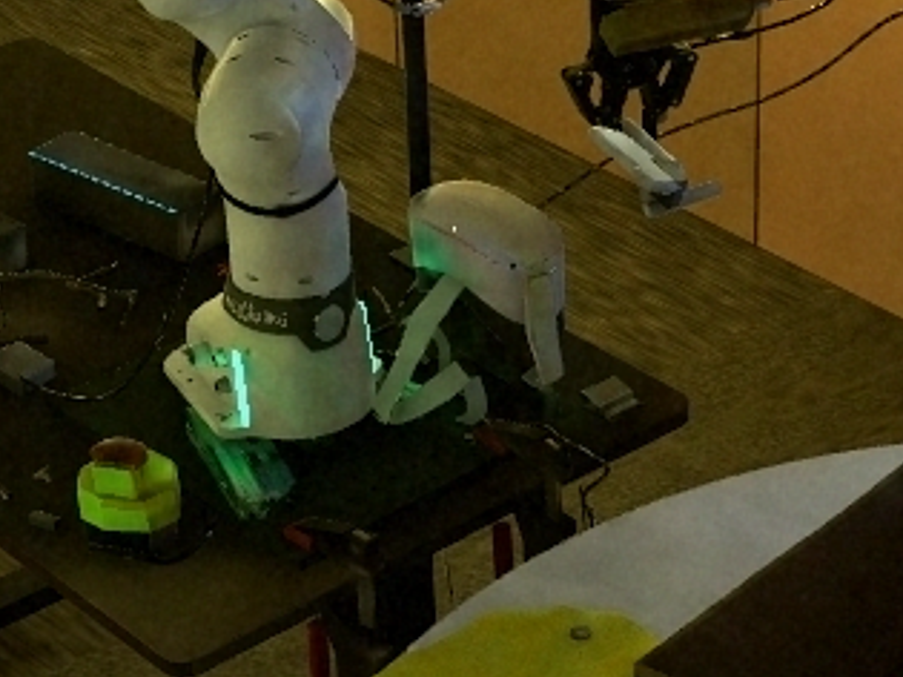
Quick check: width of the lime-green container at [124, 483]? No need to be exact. 9 centimetres.
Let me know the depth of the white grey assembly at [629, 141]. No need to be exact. 287 centimetres.
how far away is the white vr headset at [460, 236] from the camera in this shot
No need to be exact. 282 centimetres.
